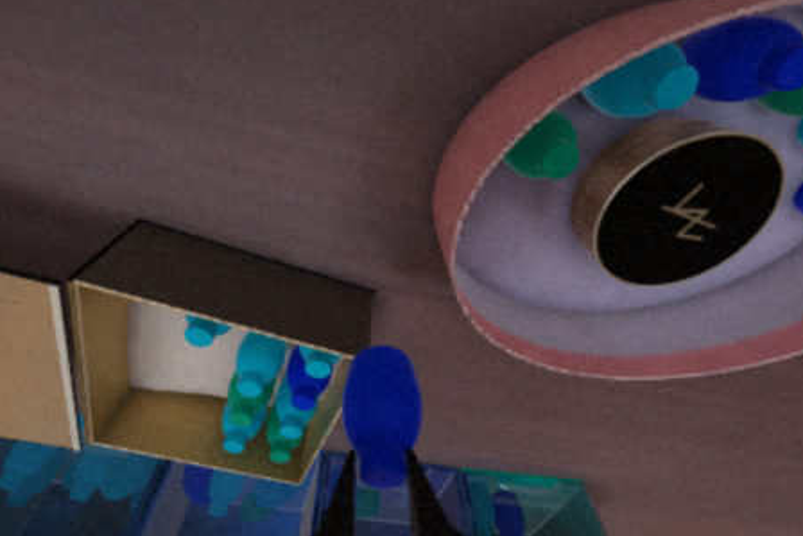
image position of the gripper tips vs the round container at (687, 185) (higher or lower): lower
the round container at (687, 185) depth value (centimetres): 15
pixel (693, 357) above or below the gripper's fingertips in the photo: above
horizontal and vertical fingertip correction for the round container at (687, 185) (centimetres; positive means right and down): [12, -7]
